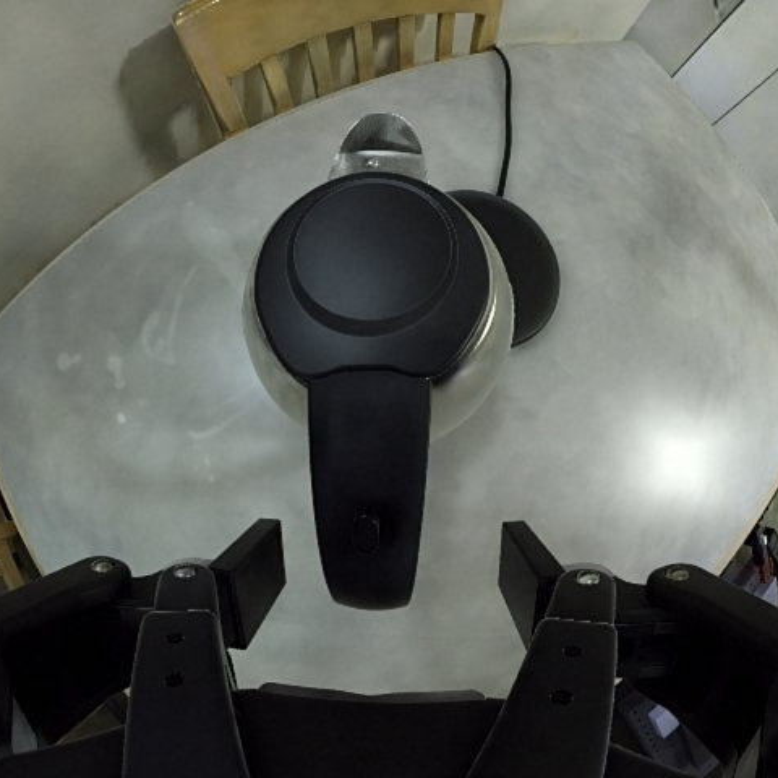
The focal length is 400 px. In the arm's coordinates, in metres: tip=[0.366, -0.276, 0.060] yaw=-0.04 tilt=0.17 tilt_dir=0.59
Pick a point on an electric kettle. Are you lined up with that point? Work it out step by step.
Electric kettle: at (360, 273)
Where the gripper would land: (386, 540)
Offset right in the image ≈ -0.010 m
Offset up in the image ≈ 0.088 m
Image right, in the arm's axes = (cos(yaw), sin(yaw)) = (cos(-0.04), sin(-0.04)) = (0.999, -0.040)
Image up, in the arm's axes = (-sin(yaw), cos(yaw)) = (0.040, 0.999)
Move = offset right * image right + offset up * image up = -0.010 * (0.999, -0.040) + 0.088 * (0.040, 0.999) = (-0.006, 0.088) m
Goal = tip + move = (0.366, -0.276) + (-0.006, 0.088) = (0.360, -0.188) m
Distance to move = sqrt((-0.006)^2 + 0.088^2) = 0.088 m
Lined up (within 0.02 m)? 0.088 >= 0.02, so no
